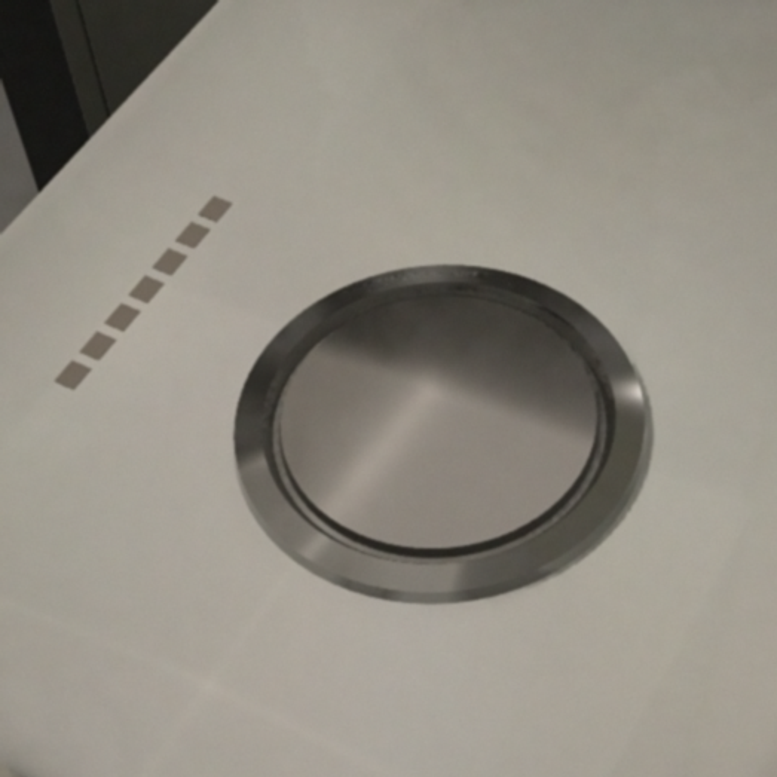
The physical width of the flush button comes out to five centimetres.
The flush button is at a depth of twenty-nine centimetres.
